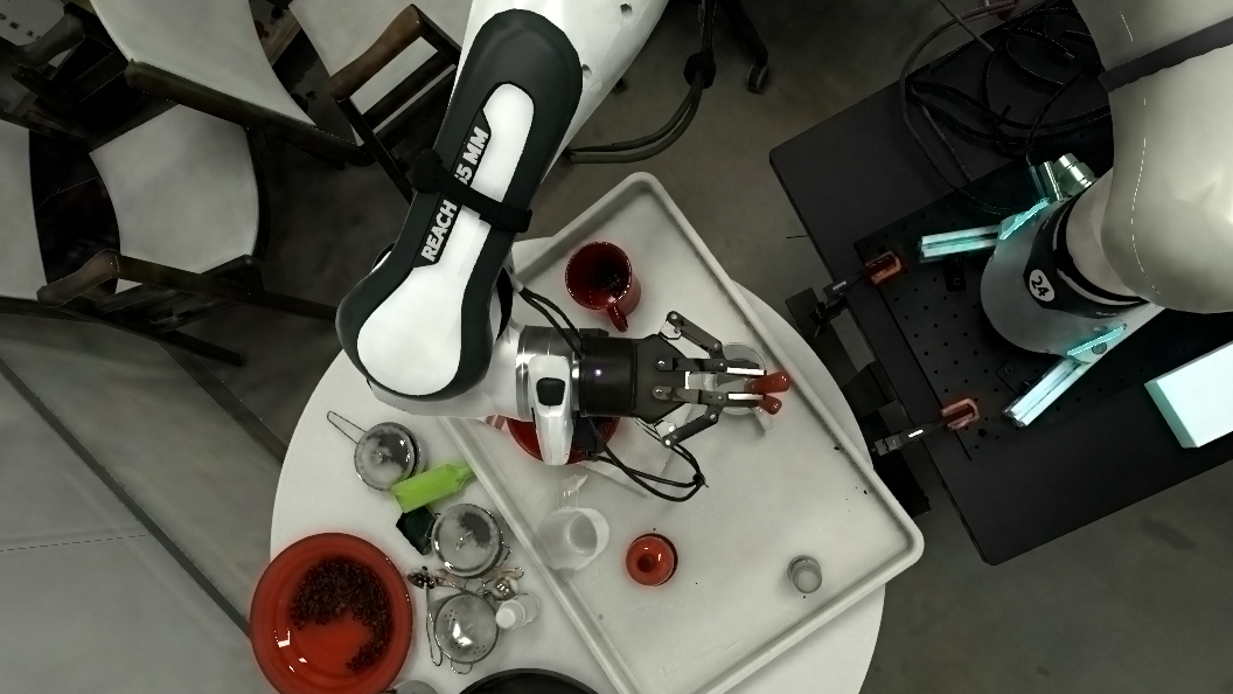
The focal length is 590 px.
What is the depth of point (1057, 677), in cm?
141.0
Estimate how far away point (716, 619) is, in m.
0.80
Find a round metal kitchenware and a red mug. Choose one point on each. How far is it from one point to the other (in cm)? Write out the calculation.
Round metal kitchenware: pixel (375, 460), depth ≈ 84.0 cm
Red mug: pixel (617, 313), depth ≈ 78.3 cm
Difference in the image plane ≈ 40.1 cm
Depth difference = 84.0 - 78.3 = 5.7 cm
Distance = √(difference in the image plane² + depth difference²) = √(40.1² + 5.7²) = 40.5 cm
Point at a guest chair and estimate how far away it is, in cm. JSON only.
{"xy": [189, 234], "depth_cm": 134.9}
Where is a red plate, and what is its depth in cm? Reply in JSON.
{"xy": [306, 658], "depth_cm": 88.5}
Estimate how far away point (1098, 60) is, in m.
0.71
